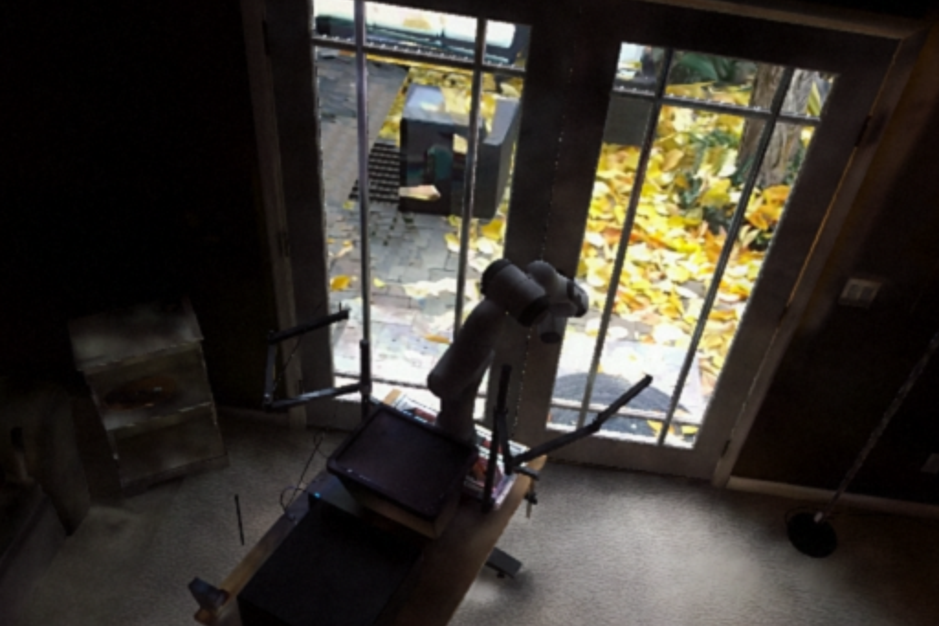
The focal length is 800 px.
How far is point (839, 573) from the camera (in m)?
3.320
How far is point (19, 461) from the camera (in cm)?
264.5
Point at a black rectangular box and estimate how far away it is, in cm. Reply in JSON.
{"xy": [347, 575], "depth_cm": 209.4}
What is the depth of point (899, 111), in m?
2.392
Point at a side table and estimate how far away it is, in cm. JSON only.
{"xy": [156, 441], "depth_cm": 328.0}
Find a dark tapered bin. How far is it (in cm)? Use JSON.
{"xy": [382, 445], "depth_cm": 232.3}
